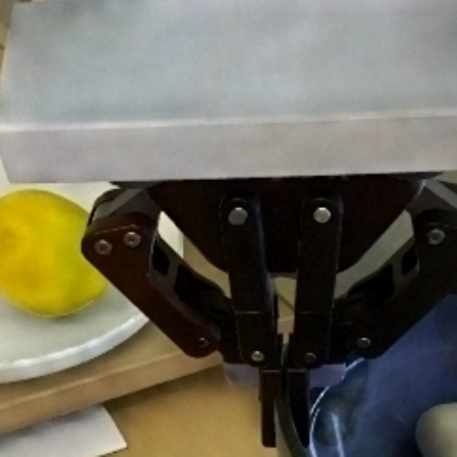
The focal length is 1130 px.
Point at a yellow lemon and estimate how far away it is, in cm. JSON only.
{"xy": [10, 242], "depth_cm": 56.5}
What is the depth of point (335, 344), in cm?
37.4
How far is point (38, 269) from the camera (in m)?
0.56
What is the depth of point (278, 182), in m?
0.34
